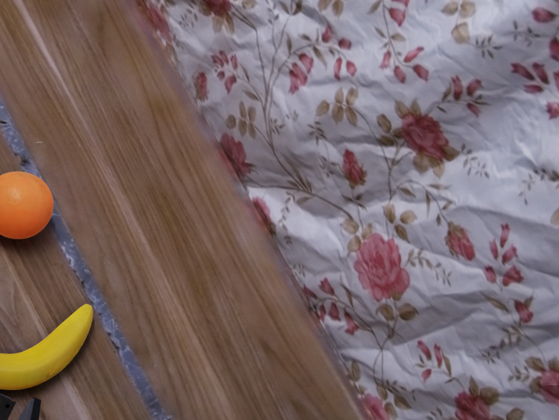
- For the banana at (42, 355) and the spot at (138, 83), whose distance to the camera is larger?
- The spot at (138, 83)
- Depth estimate for the spot at (558, 119), please. Report lengths in metres.
- 1.12 meters
- Range to the spot at (361, 28)? Report lengths in metres.
- 1.28 meters
- Verify: the spot at (14, 200) has smaller depth from the camera than the spot at (196, 192).
- Yep
- depth of the spot at (363, 53)
Report lengths in metres.
- 1.28 meters
- Say the depth of the spot at (170, 365). Report lengths in metres.
- 1.31 meters
- Distance between the spot at (170, 365) and the spot at (558, 119) please
Report lengths in metres.
- 0.51 meters
